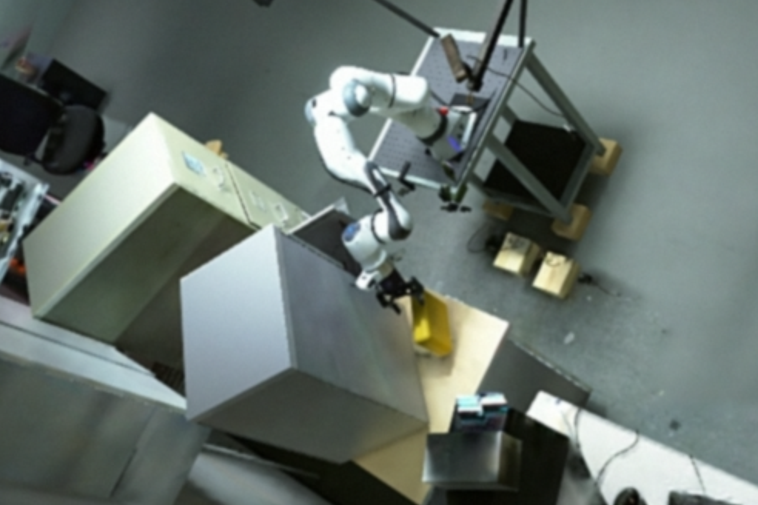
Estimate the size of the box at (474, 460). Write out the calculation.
Real size ≈ 25.0 cm
Opposite edges: (425, 459), (520, 461)
Size in the image = √((520 − 425)² + (461 − 459)²) = 95 px
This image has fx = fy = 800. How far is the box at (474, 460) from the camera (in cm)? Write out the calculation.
Depth = focal length × real size / size in the image = 800 × 25.0 / 95 = 210.5 cm
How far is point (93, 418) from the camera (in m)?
2.157
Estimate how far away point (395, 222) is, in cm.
238.6
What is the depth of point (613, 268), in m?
3.445
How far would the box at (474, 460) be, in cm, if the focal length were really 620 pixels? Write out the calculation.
Depth = focal length × real size / size in the image = 620 × 25.0 / 95 = 163.2 cm
